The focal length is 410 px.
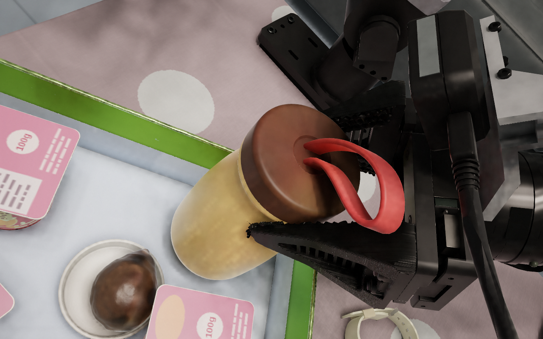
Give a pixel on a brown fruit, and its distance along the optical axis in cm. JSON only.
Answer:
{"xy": [126, 288], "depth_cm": 24.9}

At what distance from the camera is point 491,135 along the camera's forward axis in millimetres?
174

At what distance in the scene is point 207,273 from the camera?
0.903 feet

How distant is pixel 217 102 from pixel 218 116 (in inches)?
0.63

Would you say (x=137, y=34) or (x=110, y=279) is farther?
(x=137, y=34)

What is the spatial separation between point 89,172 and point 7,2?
0.73 metres

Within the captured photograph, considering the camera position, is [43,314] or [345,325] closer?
[43,314]

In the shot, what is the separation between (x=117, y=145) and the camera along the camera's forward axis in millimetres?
310

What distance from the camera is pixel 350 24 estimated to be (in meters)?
0.36

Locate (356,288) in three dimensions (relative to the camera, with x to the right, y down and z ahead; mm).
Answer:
(44, 61, 211)

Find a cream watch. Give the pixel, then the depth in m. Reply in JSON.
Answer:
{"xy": [351, 333], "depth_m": 0.344}

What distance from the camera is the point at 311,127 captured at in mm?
208

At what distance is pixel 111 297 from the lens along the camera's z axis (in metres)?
0.25

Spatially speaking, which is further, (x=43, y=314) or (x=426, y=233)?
(x=43, y=314)

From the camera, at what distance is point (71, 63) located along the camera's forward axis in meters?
0.35

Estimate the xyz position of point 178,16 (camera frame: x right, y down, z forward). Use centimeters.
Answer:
(-9.7, -16.0, 42.7)

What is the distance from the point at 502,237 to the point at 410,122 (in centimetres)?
7.2

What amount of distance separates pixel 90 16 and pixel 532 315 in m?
0.57

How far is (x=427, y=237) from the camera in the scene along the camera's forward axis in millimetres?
170
